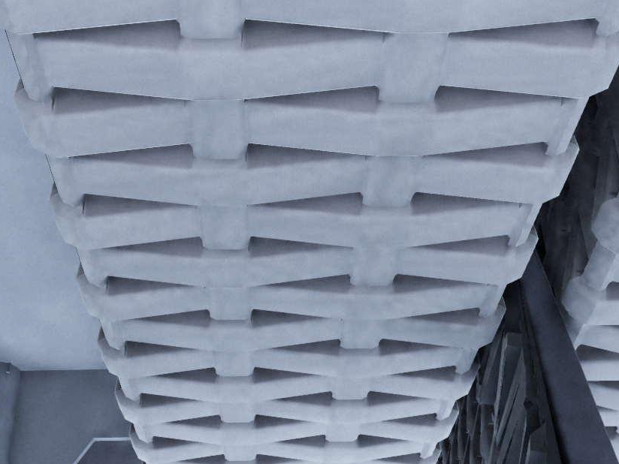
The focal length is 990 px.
Prompt: The spot at x=146, y=15 or the spot at x=230, y=449: which one is nearer the camera?
Response: the spot at x=146, y=15

Prompt: Say which is more distant from the camera: the spot at x=84, y=146 or the spot at x=206, y=442.
Response: the spot at x=206, y=442

Prompt: From the camera, how far is the spot at x=53, y=113? I need it in inches.
Response: 3.8 in

Prompt: distance from camera to the spot at x=177, y=432? I need it in inches.
Response: 6.6 in

Prompt: please estimate depth for the spot at x=150, y=152
I need it in inches.
Response: 4.1 in

Prompt: Q: distance between the spot at x=146, y=15 and the spot at x=230, y=449? I need it in inches.
Response: 4.1 in

